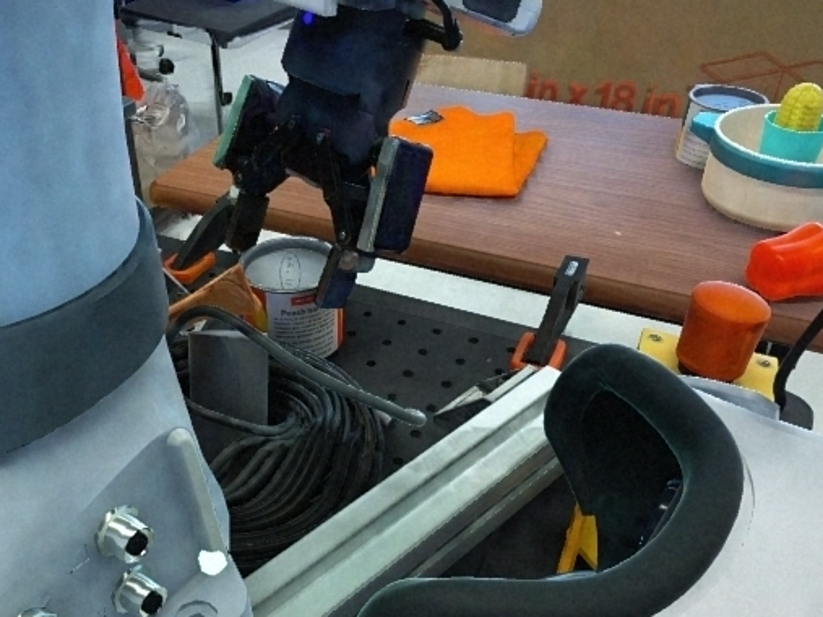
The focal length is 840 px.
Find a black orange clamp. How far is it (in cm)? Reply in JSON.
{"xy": [567, 288], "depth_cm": 53.7}
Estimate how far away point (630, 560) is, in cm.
25.2
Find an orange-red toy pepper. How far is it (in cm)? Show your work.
Position in the image: (786, 263)
Edge pixels: (792, 230), (800, 295)
Size in pixels = √((800 - 792)² + (295 - 230)²) = 65 px
Physical size ≈ 4.6 cm
Depth = focal length × physical size / size in pixels = 840 × 4.6 / 65 = 59.4 cm
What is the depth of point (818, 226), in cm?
58.1
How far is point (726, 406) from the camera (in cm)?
31.7
